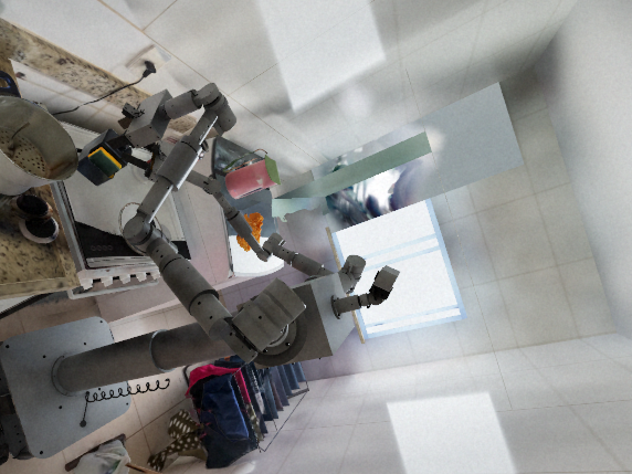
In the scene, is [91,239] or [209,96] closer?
[209,96]

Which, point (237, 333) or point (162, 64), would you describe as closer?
point (237, 333)

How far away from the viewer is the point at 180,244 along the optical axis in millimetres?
1332

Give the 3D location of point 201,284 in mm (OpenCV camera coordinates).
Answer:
(-228, 93, 592)

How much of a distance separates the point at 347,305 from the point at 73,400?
1239 mm

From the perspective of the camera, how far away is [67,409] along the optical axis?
44.19 inches

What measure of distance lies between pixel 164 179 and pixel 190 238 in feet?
2.887

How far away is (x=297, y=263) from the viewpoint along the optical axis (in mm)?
1365

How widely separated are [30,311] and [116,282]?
0.344m

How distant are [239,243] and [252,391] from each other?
84.3 cm

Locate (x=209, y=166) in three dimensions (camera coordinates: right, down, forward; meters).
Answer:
(-0.524, -0.303, 1.527)

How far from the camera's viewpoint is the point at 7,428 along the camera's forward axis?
0.998 m

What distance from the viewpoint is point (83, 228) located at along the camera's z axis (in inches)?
36.05

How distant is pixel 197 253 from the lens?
60.13 inches

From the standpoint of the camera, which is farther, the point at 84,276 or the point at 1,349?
the point at 1,349

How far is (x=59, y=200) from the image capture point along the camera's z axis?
91.1 cm

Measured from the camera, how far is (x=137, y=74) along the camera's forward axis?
1.083 m
